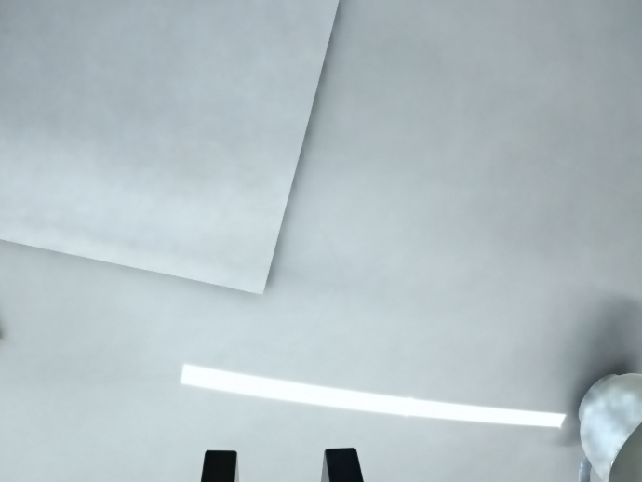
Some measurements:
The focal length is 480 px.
Compute the depth of the white teacup located at <615, 425> in camera coordinates. No need to be exact. Use a full sentence. The white teacup located at <615, 425> is at a depth of 20 centimetres.
Tell which is farther away: the point at <291, 23> or the point at <566, 265>. Use a full sentence. Between the point at <291, 23> and the point at <566, 265>, the object deeper in the scene is the point at <566, 265>.
Could you check which is nearer to the camera, the point at <378, 108> or the point at <355, 461>? Use a full sentence. Between the point at <378, 108> and the point at <355, 461>, the one closer to the camera is the point at <355, 461>.
How much distance separates the camera from the point at <488, 178>? No need to be exact. Use a full sentence. The distance from the camera to the point at <488, 178> is 19 centimetres.
Estimate, in the real 3D scene, the distance from the point at <232, 252> to the white teacup located at <615, 425>. No need to be exact. Use a full sentence. Measured point to point, the point at <232, 252> and the white teacup located at <615, 425> are 20 centimetres apart.
I want to know how far the point at <587, 102> is from the camera. No need to be exact. Use a full sentence. The point at <587, 102> lies at roughly 19 centimetres from the camera.
Estimate how far from the lens the point at <232, 252> is. No need to be exact. Use a full sentence. The range from the camera to the point at <232, 252> is 18 centimetres.
